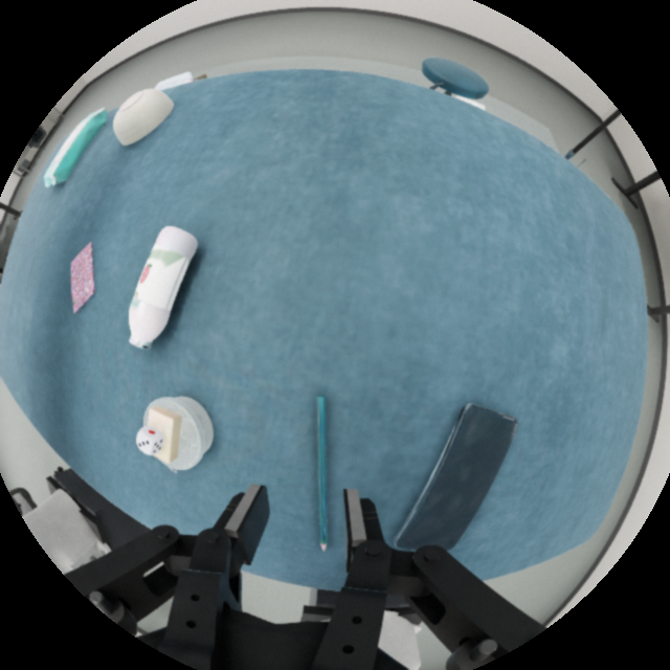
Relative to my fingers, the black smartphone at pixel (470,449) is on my right.
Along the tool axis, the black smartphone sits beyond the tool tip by 88 mm.
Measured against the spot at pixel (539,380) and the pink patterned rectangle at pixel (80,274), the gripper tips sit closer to the spot at pixel (539,380).
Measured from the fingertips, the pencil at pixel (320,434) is 91 mm away.
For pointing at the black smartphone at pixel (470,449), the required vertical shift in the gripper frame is down.
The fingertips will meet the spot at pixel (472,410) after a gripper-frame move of 135 mm right, 15 mm up and 91 mm forward.
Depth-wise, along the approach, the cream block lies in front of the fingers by 57 mm.
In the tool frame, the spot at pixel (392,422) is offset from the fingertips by 63 mm right, 8 mm up and 99 mm forward.
